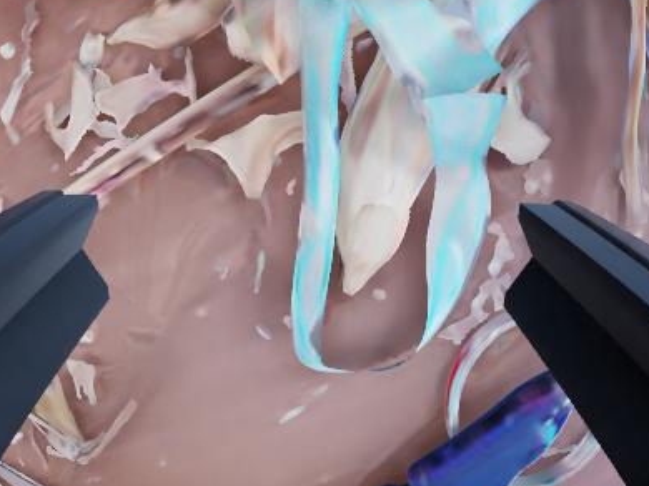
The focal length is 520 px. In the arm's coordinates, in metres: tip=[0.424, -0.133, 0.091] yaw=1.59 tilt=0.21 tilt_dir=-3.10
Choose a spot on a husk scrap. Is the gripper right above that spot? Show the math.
Husk scrap: pixel (247, 160)
Spot straight below the gripper: (306, 204)
Offset right in the image ≈ -0.023 m
Offset up in the image ≈ 0.014 m
Image right, in the arm's axes = (cos(yaw), sin(yaw)) = (cos(1.59), sin(1.59)) = (-0.019, 1.000)
Image up, in the arm's axes = (-sin(yaw), cos(yaw)) = (-1.000, -0.019)
Move = offset right × image right + offset up × image up = -0.023 × (-0.019, 1.000) + 0.014 × (-1.000, -0.019) = (-0.014, -0.023) m
Target = tip + move = (0.424, -0.133) + (-0.014, -0.023) = (0.410, -0.156) m
Distance to move = √((-0.014)² + (-0.023)²) = 0.027 m
Lined up (within 0.02 m)? 0.027 ≥ 0.02, so no
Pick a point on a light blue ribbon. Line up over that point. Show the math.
Light blue ribbon: pixel (416, 40)
Spot straight below the gripper: (306, 204)
Offset right in the image ≈ 0.033 m
Offset up in the image ≈ 0.053 m
Image right, in the arm's axes = (cos(yaw), sin(yaw)) = (cos(1.59), sin(1.59)) = (-0.019, 1.000)
Image up, in the arm's axes = (-sin(yaw), cos(yaw)) = (-1.000, -0.019)
Move = offset right × image right + offset up × image up = 0.033 × (-0.019, 1.000) + 0.053 × (-1.000, -0.019) = (-0.054, 0.032) m
Target = tip + move = (0.424, -0.133) + (-0.054, 0.032) = (0.370, -0.101) m
Distance to move = √((-0.054)² + 0.032²) = 0.063 m
Lined up to begin with (within 0.02 m)? 0.063 ≥ 0.02, so no
